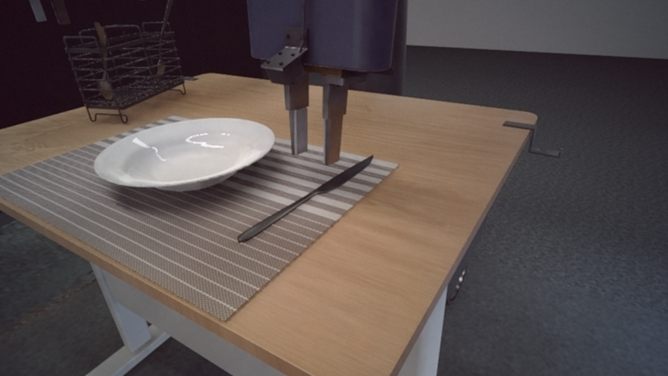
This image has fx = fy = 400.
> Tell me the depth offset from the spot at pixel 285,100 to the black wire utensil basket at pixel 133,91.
By about 36.8 cm.
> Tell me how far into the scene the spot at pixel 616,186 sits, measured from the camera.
167.9 cm.
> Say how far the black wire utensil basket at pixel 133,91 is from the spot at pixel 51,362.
Around 75.0 cm, point to point.
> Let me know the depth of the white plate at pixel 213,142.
The depth is 55.8 cm.
